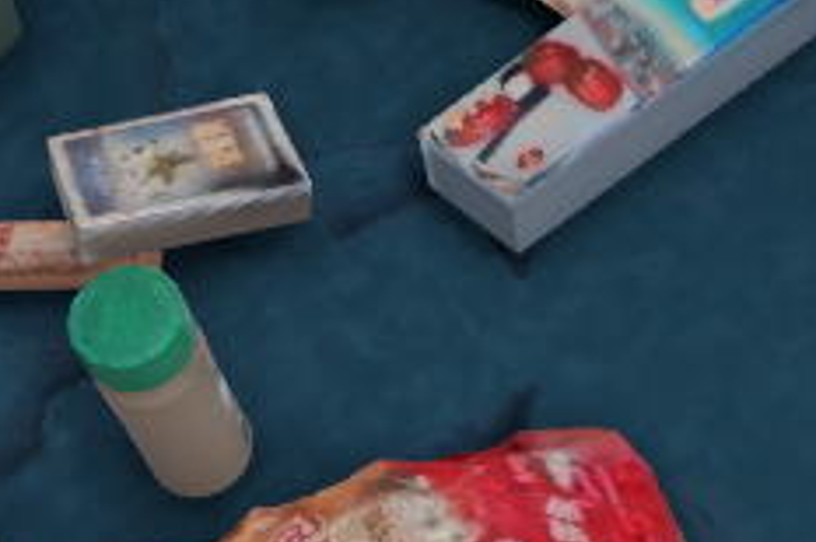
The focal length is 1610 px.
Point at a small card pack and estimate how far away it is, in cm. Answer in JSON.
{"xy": [96, 180], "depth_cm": 60.6}
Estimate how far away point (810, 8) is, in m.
0.590
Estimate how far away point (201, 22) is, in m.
0.684
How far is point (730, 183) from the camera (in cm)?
59.2
